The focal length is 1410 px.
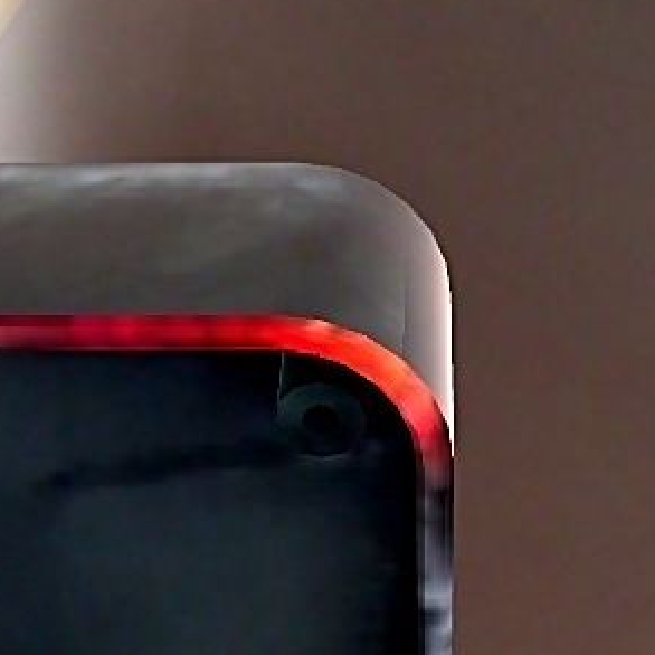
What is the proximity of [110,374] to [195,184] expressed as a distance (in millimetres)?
21

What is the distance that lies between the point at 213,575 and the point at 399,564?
16 millimetres

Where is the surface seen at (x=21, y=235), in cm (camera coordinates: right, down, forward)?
(-2.0, -0.6, 9.3)

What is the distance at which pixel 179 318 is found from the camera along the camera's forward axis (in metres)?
0.084

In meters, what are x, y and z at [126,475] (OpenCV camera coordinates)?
(-0.017, 0.012, 0.118)

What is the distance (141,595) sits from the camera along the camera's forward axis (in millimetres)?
125

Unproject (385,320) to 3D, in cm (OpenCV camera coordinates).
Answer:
(0.4, 0.0, 8.7)

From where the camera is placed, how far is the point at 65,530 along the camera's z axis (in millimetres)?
121

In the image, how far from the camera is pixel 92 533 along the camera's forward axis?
121 millimetres

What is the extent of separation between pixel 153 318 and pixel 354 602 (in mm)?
49

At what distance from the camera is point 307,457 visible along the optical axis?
0.116 meters

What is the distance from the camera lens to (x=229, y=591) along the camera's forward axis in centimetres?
12.4

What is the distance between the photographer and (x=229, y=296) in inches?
3.36

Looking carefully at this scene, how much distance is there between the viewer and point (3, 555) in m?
0.123

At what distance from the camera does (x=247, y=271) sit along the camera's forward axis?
0.288ft
